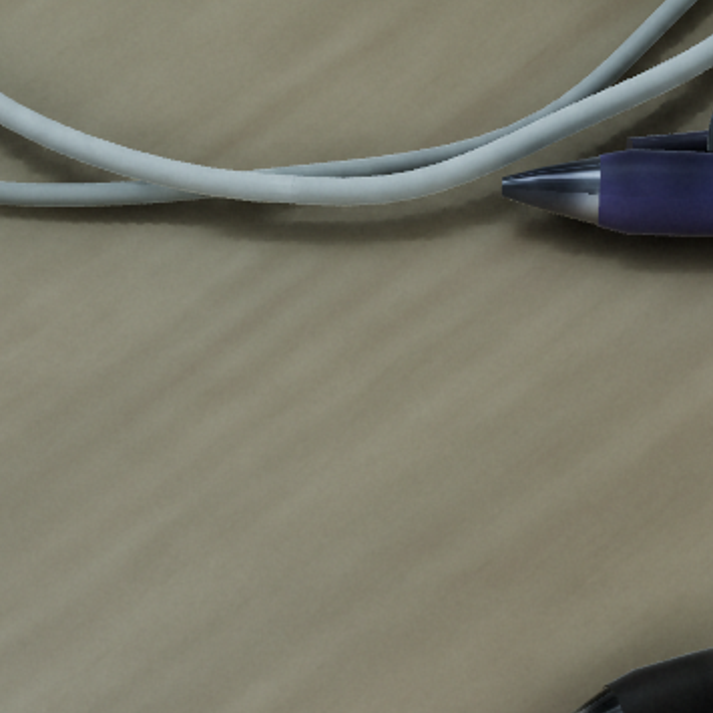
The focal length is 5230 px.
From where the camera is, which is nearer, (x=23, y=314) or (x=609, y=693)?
(x=609, y=693)

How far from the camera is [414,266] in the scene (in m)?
0.699

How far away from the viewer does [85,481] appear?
678 millimetres

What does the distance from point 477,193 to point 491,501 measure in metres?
0.051

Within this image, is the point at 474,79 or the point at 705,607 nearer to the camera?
the point at 705,607

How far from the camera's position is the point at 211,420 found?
2.245ft

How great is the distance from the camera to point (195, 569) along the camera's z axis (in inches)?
26.39

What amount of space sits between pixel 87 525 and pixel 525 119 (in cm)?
8.8

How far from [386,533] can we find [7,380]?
0.056m

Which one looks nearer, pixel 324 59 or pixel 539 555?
pixel 539 555

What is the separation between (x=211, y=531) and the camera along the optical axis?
26.53 inches

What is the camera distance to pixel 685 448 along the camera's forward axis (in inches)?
26.83

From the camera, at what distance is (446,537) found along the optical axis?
0.673 meters

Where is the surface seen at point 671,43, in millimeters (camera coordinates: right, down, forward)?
(44, -43, 723)

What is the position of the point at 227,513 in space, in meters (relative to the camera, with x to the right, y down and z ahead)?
(-0.017, 0.020, 0.675)

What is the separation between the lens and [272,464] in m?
0.680

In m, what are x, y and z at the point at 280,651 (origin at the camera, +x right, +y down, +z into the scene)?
(-0.010, 0.037, 0.663)

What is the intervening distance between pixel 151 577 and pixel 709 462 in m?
0.074

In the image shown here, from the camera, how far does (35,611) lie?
66.6 cm

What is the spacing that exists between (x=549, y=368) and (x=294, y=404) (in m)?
0.034
